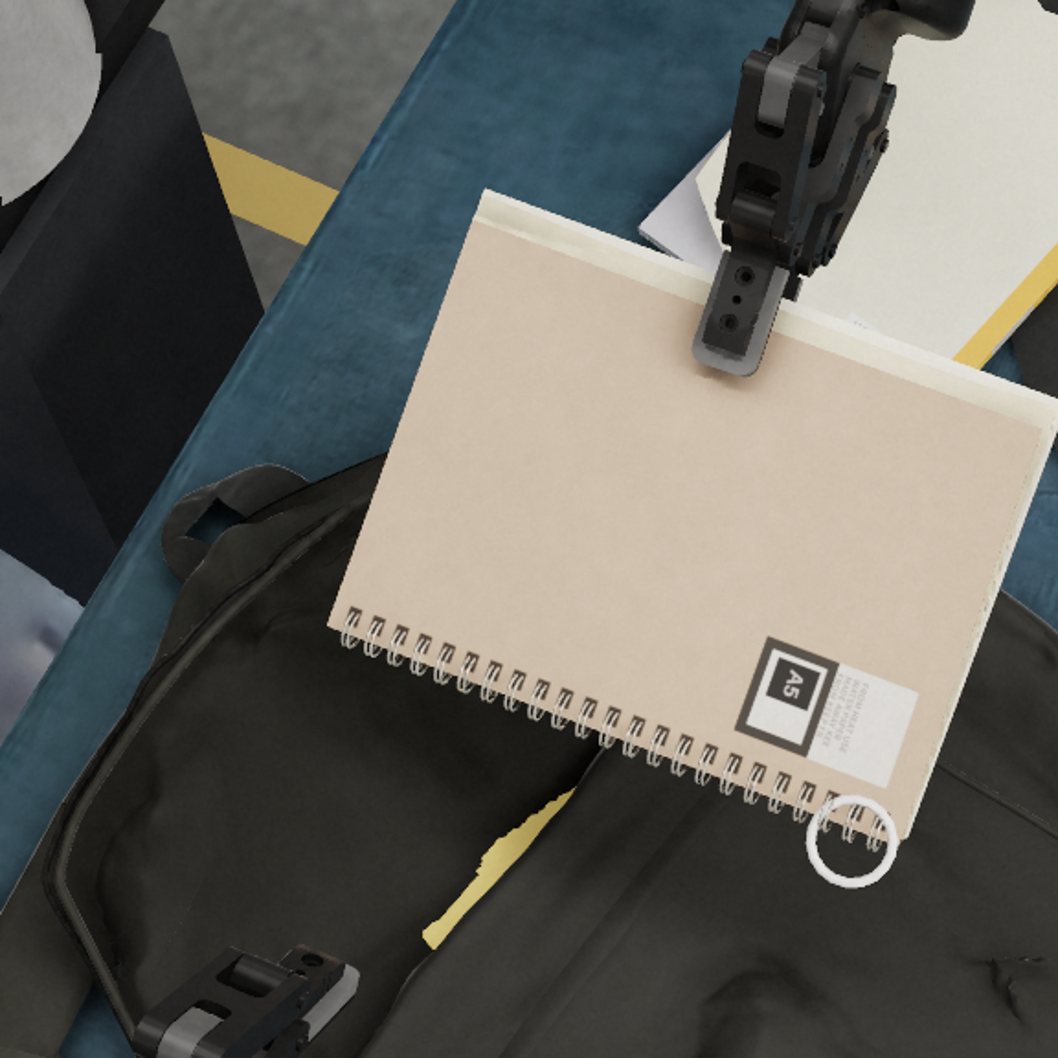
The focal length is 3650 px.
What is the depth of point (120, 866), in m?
1.314
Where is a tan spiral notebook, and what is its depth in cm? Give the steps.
Position in the image: (834, 577)
Endpoints: (395, 438), (975, 652)
Apparent size = sqrt((975 - 395)^2 + (652 - 438)^2) = 618 px
Actual size ≈ 20.7 cm
Distance from the camera = focal length * actual size / apparent size = 3650 * 20.7 / 618 = 122.3 cm
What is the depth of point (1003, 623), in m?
1.372
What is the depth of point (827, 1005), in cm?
131.2
